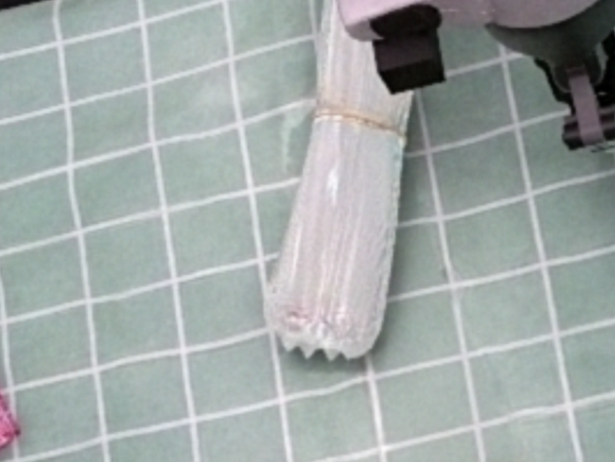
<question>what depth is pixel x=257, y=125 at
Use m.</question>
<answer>1.5 m.</answer>
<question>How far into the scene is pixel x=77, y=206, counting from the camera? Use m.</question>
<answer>1.5 m.</answer>
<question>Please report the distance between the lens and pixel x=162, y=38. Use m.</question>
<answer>1.5 m.</answer>
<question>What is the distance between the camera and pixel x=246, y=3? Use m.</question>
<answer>1.5 m.</answer>
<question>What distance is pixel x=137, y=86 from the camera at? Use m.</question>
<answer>1.5 m.</answer>
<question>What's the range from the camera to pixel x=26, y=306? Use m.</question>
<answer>1.5 m.</answer>
